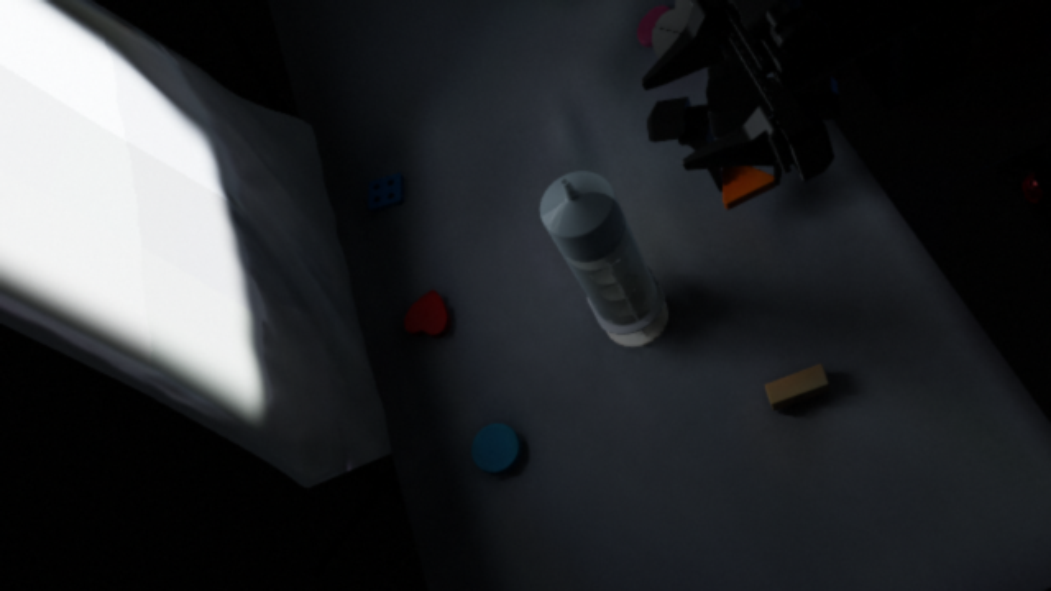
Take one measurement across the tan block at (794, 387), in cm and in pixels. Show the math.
Real span ≈ 5.7 cm
Edges: (768, 397), (825, 377)
Apparent span = √((825 - 768)² + (397 - 377)²) = 60 px
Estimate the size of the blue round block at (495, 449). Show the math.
Real span ≈ 5.4 cm
Edges: (478, 467), (514, 431)
Apparent span = √((514 - 478)² + (467 - 431)²) = 51 px
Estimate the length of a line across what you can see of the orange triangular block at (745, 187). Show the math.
Real span ≈ 5.3 cm
Edges: (722, 187), (773, 187)
Apparent span = 773 - 722 = 51 px
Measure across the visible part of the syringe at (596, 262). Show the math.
Real span ≈ 6.5 cm
Edges: (574, 274), (636, 243)
Apparent span = √((636 - 574)² + (274 - 243)²) = 69 px
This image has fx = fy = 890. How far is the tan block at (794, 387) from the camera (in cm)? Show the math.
Distance = focal length × real span / apparent span = 890 × 5.7 / 60 = 84.5 cm
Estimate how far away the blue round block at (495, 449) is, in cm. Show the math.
Distance = focal length × real span / apparent span = 890 × 5.4 / 51 = 94.2 cm
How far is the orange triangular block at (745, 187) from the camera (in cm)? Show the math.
Distance = focal length × real span / apparent span = 890 × 5.3 / 51 = 92.5 cm
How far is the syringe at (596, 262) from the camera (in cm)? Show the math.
Distance = focal length × real span / apparent span = 890 × 6.5 / 69 = 83.8 cm
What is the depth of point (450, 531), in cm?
94.3
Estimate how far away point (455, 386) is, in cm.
101.5
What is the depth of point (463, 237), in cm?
110.0
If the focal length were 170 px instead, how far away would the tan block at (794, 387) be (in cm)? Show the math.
Distance = focal length × real span / apparent span = 170 × 5.7 / 60 = 16.1 cm
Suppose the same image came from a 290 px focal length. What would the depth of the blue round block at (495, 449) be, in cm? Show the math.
Distance = focal length × real span / apparent span = 290 × 5.4 / 51 = 30.7 cm
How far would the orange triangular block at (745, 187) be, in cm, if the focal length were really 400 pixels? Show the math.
Distance = focal length × real span / apparent span = 400 × 5.3 / 51 = 41.6 cm
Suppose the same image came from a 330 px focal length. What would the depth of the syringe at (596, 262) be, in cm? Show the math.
Distance = focal length × real span / apparent span = 330 × 6.5 / 69 = 31.1 cm
